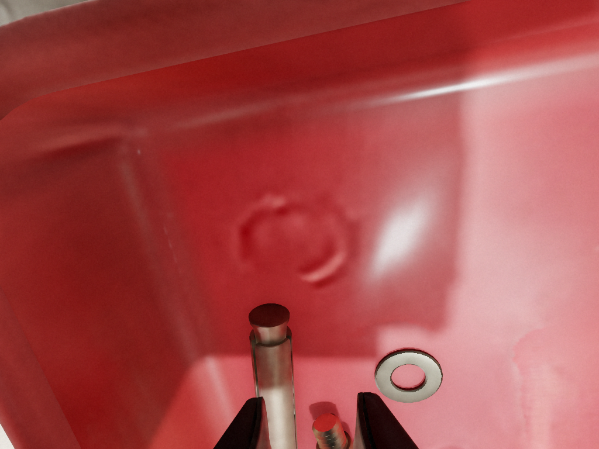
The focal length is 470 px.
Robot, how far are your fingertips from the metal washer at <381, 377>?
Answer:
1.1 inches
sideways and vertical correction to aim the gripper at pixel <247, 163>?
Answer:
0.5 inches left; 1.9 inches up
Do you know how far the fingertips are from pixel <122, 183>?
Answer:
2.5 inches
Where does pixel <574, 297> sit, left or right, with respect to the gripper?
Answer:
Right
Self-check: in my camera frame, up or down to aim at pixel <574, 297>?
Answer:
Up
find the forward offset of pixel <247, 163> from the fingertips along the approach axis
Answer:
0.9 inches
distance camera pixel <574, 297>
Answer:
4.1 inches
